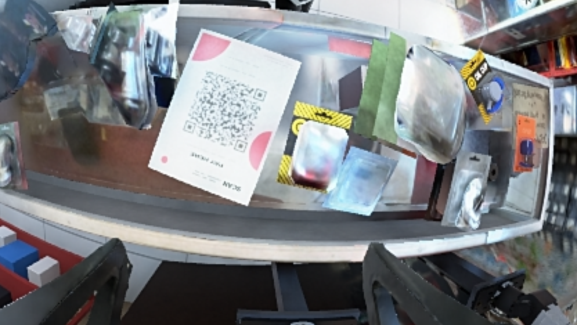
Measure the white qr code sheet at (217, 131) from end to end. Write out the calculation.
Real size ≈ 22.0 cm
Endpoints: (197, 186), (250, 44)
Size in pixels = √((250 - 197)² + (186 - 44)²) = 152 px
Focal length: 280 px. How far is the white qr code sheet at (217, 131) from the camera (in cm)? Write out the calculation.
Distance = focal length × real size / size in pixels = 280 × 22.0 / 152 = 40.5 cm
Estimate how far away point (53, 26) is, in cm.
36.2
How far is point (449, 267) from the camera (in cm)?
56.4
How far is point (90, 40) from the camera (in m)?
0.356
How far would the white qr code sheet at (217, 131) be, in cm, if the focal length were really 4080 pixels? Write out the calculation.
Distance = focal length × real size / size in pixels = 4080 × 22.0 / 152 = 590.5 cm
